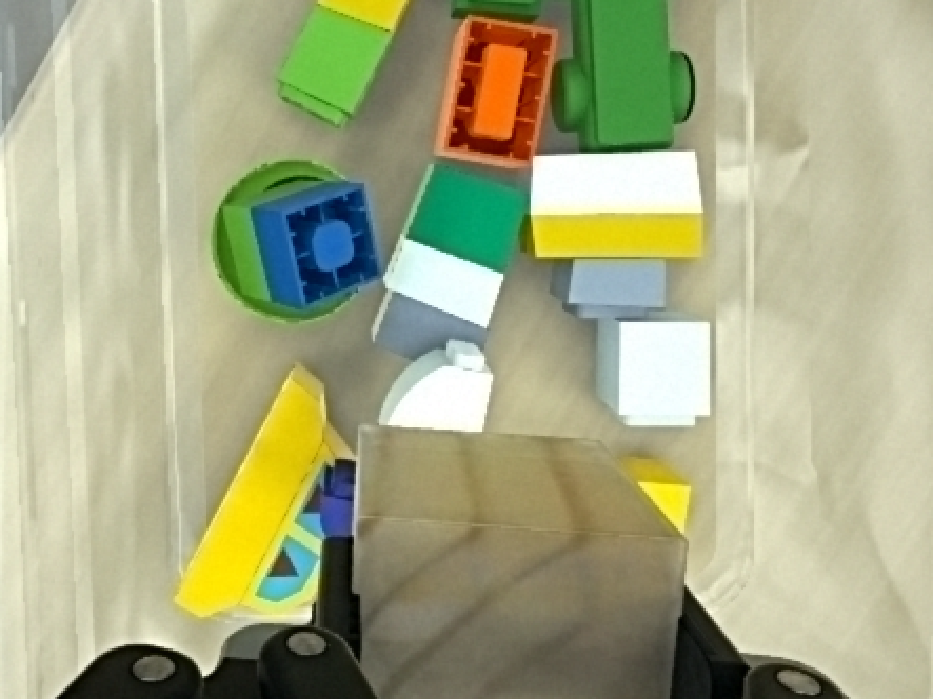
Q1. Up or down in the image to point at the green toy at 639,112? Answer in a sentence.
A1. From the wrist cam's viewpoint, getting the tool on the green toy at 639,112 means going up.

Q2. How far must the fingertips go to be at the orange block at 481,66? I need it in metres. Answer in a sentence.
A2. Measured at the fingertips, my distance to the orange block at 481,66 is 0.20 m.

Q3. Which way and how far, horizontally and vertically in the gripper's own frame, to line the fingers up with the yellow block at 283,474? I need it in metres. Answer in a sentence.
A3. In the gripper's own frame, pointing the fingers straight at the yellow block at 283,474 calls for a shift of 0.05 m to the left and 0.04 m down.

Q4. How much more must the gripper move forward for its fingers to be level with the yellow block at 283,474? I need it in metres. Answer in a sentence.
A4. The gripper's remaining advance to be level with the yellow block at 283,474 is 0.16 m.

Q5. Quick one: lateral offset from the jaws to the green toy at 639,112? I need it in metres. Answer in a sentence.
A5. Taken left-right from the claw, the green toy at 639,112 is located 0.08 m to the right.

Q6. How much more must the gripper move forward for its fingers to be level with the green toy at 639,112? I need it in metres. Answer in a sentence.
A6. The fingertips would come level with the green toy at 639,112 after a forward move of 0.16 m.

